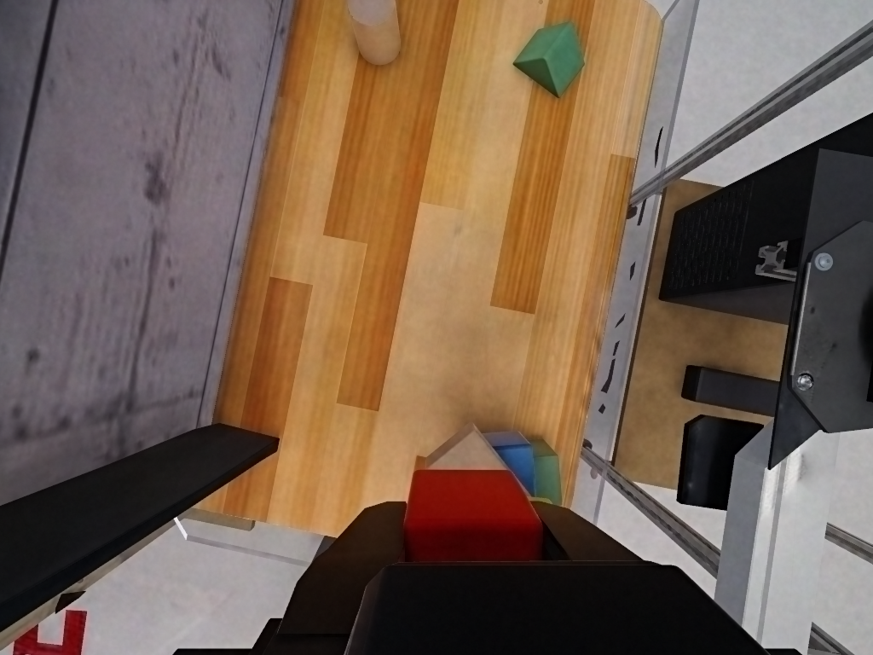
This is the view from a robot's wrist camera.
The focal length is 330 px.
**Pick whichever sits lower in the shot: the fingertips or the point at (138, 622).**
the point at (138, 622)

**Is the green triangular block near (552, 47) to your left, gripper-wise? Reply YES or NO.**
NO

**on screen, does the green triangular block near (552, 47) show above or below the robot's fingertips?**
above

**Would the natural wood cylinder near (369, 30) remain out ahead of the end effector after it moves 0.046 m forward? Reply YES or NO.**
YES

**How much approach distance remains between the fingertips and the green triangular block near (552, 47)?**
about 0.109 m

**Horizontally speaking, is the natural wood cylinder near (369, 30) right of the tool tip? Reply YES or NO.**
NO

